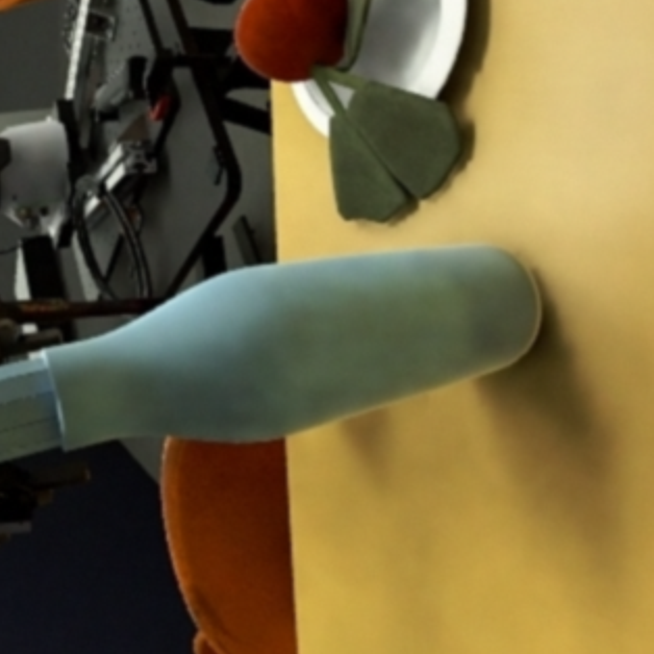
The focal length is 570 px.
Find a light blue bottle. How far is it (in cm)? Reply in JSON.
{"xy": [192, 384], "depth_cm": 18.8}
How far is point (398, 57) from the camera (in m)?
0.310
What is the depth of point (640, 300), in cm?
23.3
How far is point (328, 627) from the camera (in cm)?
55.7
